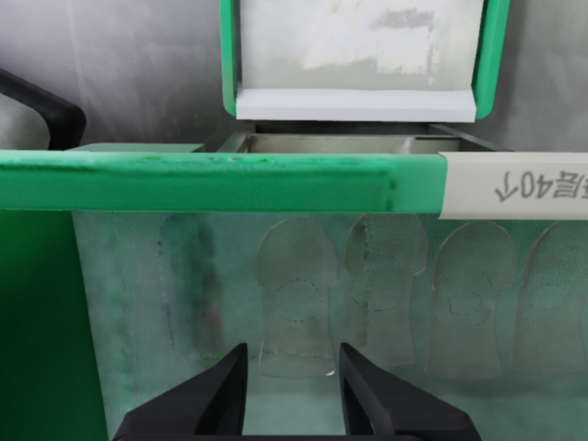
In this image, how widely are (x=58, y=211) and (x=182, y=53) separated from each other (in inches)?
21.15

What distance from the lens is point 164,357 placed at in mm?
220

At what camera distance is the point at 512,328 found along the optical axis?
216mm

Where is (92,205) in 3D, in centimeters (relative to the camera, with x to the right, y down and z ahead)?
(-5.1, -0.4, 11.1)

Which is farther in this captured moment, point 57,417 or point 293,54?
point 293,54

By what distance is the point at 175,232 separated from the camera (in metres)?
0.20

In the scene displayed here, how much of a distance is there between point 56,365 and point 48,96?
516 mm

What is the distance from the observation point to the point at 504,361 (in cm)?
22.3

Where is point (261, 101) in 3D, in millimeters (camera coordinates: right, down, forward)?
(-45, -162, 598)

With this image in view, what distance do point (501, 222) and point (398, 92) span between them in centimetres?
44.8

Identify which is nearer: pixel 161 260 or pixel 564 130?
pixel 161 260

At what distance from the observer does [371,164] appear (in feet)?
0.36

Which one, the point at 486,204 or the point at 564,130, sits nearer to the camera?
the point at 486,204

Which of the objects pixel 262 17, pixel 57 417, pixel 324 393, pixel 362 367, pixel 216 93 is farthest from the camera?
pixel 216 93

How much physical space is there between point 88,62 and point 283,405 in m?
0.62

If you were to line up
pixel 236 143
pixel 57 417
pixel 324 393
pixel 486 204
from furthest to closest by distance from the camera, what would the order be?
pixel 236 143 → pixel 324 393 → pixel 57 417 → pixel 486 204

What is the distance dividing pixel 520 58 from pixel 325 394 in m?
0.63

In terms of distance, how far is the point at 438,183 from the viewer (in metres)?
0.11

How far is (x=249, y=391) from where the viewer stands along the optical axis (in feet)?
0.75

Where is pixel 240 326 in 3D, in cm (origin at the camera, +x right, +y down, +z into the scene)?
(-2.6, 5.2, 21.5)

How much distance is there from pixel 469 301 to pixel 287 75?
1.533 feet

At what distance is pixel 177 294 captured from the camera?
20.9 cm

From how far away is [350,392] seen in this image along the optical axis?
0.16 metres
